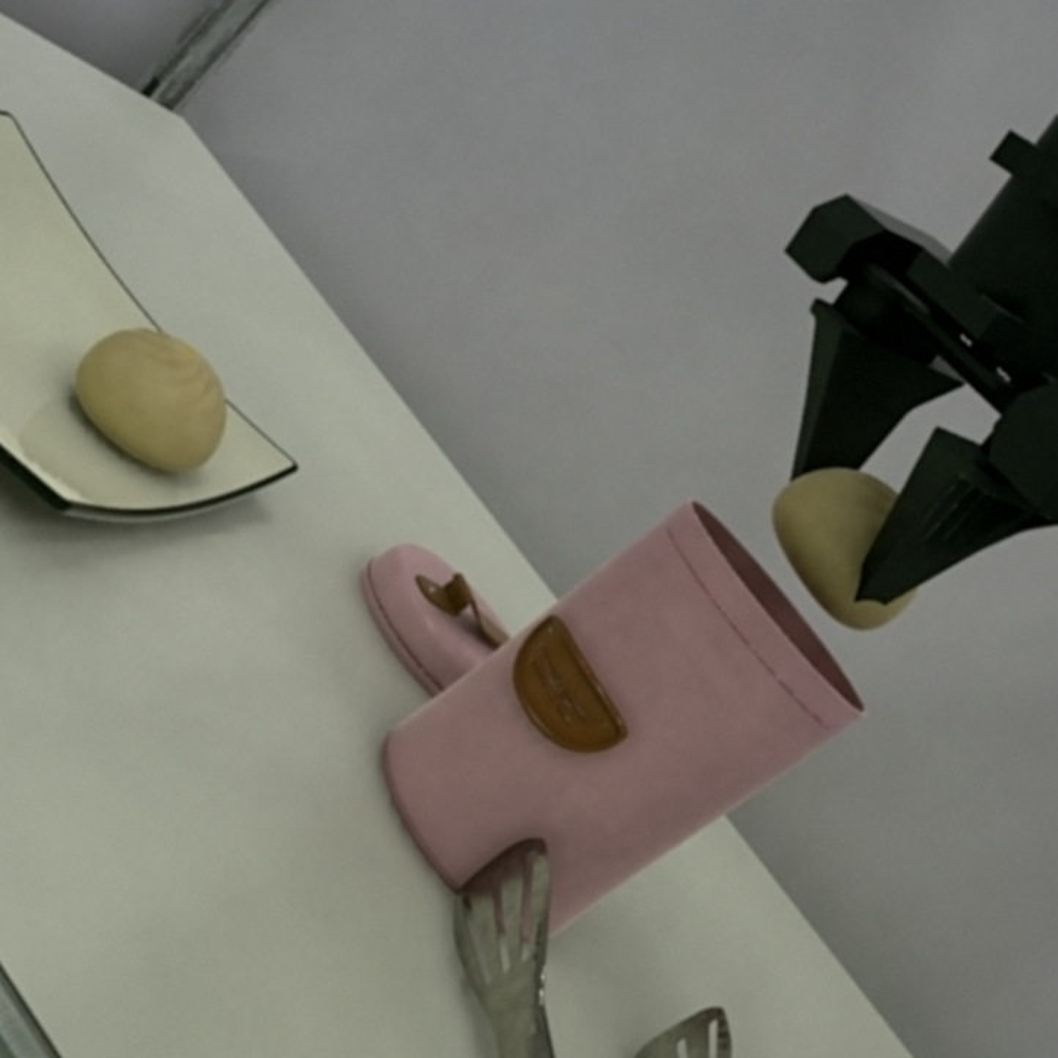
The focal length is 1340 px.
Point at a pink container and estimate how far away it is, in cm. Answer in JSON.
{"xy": [475, 770], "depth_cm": 50.1}
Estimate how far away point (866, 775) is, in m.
0.931
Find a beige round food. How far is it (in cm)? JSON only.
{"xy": [125, 375], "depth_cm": 49.5}
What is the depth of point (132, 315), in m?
0.606
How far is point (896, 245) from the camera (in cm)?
47.4
